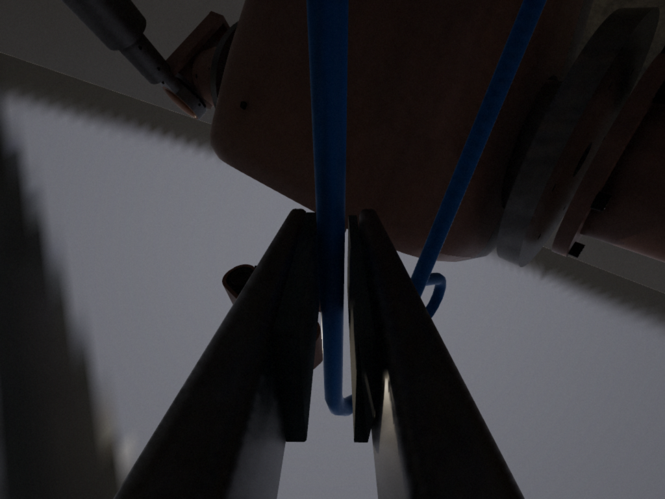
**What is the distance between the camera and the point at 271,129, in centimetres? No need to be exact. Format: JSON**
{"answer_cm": 26}

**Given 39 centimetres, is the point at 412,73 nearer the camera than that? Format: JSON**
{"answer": true}

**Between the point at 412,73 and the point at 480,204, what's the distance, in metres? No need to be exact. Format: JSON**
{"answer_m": 0.09}

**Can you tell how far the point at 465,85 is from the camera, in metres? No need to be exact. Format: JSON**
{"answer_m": 0.17}

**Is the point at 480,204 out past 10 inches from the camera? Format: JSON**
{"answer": false}

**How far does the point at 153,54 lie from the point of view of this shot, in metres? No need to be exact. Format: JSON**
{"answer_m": 0.45}

